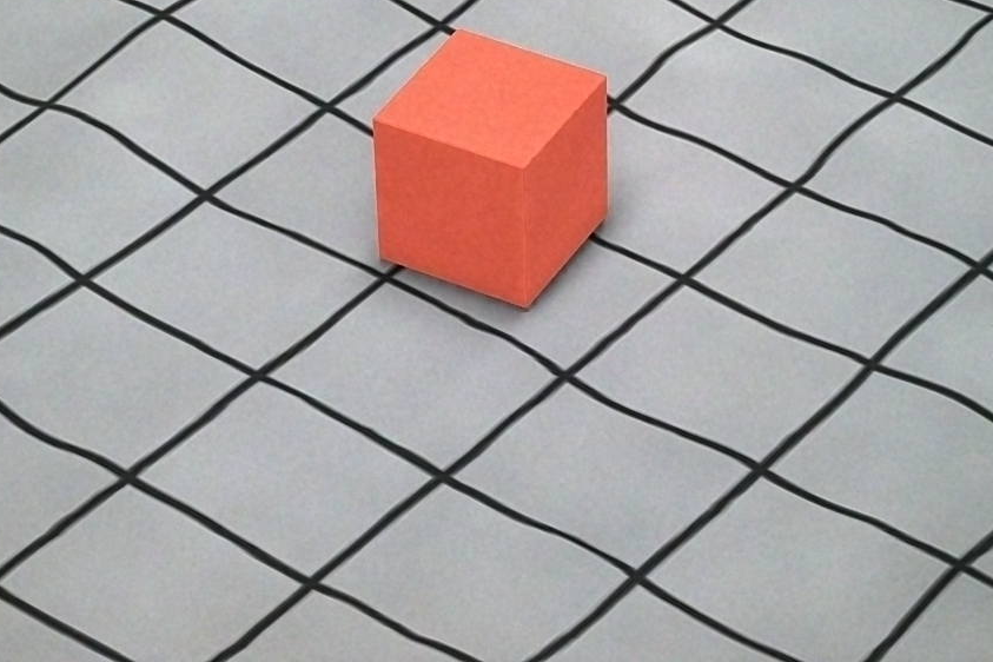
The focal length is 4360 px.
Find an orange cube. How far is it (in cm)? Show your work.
Pixel: (511, 121)
Edge pixels: (452, 282), (527, 49)
Size in the image = √((527 - 452)² + (282 - 49)²) = 245 px
Actual size ≈ 5.0 cm
Depth = focal length × actual size / size in the image = 4360 × 5.0 / 245 = 89.0 cm
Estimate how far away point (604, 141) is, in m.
0.904
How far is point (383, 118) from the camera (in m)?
0.884
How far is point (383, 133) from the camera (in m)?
0.885
